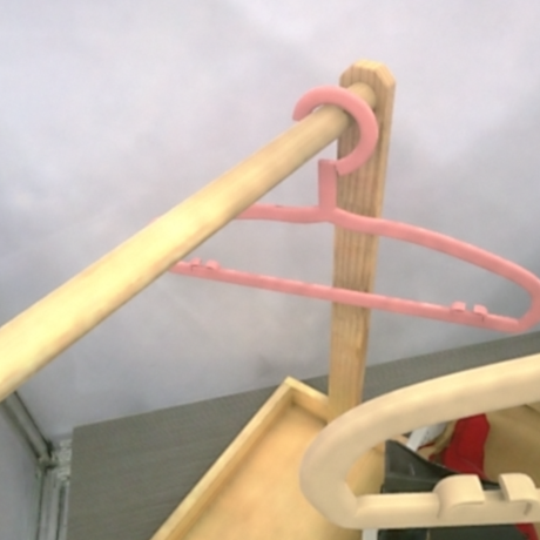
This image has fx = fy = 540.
How far away does the thick pink hanger at (279, 213) sit from the point where this was shot? Round it. Its depth is about 20 in.
As seen in the photo, which lies farther from the camera: the point at (38, 365) or the point at (291, 483)? Looks like the point at (291, 483).
Give an estimate of the distance between the thick pink hanger at (279, 213) and the point at (296, 453). Round it. The distance is about 18 in.
